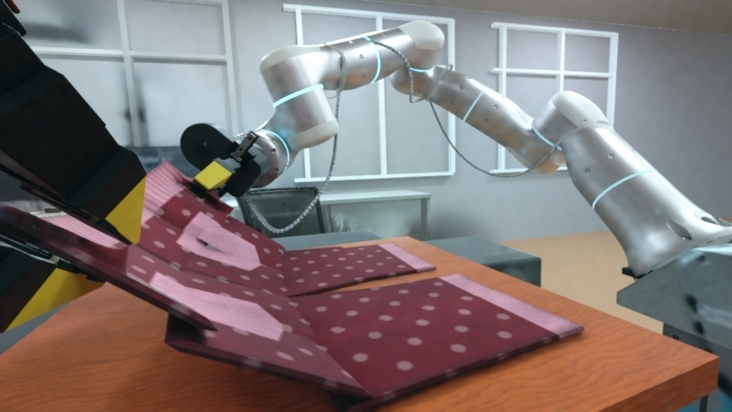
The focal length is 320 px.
[request] Estimate how far from the lens the short trousers near <263, 301> is. Answer in cm. Leave out the unit.
[reply] 23.3
[request] Work out how far the point at <532, 357> is from the camera's viewpoint. Answer in cm. Leave out the unit.
[reply] 18.2
[request] how far away is the point at <604, 176> from the camera in this shot
Answer in cm. Leave out the unit.
[reply] 61.8
[request] depth from camera for the point at <339, 346>
Answer in cm. Leave out the unit.
[reply] 19.2
[request] How far from the camera would you say the point at <70, 337> is in cm? Leave out the unit.
[reply] 22.5
[request] The point at <642, 242> — depth in cm? Leave out the unit.
[reply] 54.9
